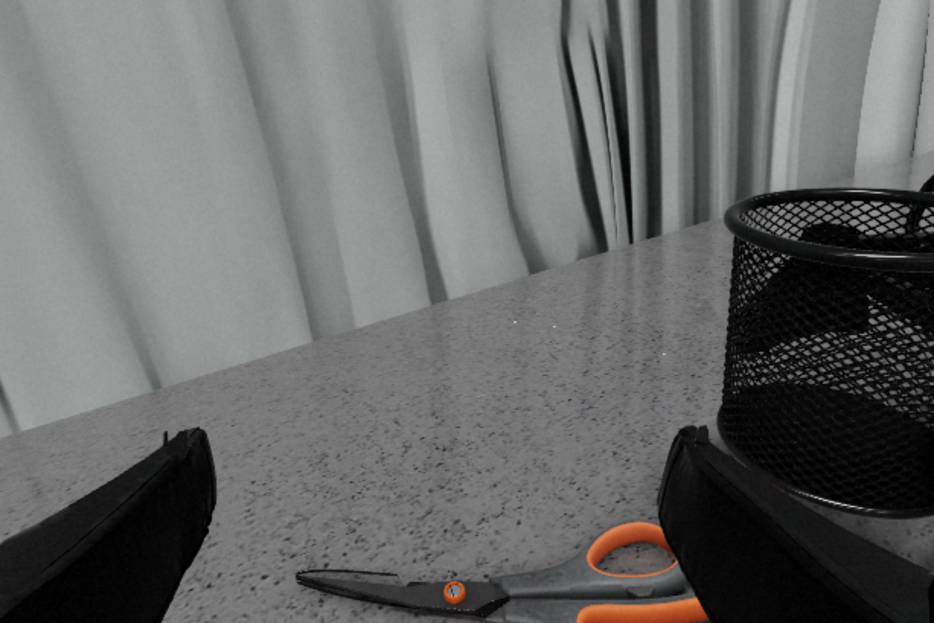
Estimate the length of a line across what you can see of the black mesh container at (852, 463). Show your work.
True size: about 12.7 cm
Opposite edges: (857, 514), (870, 188)
Size in pixels = sqrt((870 - 857)^2 + (514 - 188)^2) = 326 px
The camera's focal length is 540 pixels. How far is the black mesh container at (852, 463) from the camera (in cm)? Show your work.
Depth = focal length * true size / size in pixels = 540 * 12.7 / 326 = 21.0 cm
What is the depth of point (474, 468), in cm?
33.7
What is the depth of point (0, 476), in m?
0.400
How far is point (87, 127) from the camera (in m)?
0.463
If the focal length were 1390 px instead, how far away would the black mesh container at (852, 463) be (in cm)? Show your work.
Depth = focal length * true size / size in pixels = 1390 * 12.7 / 326 = 54.2 cm
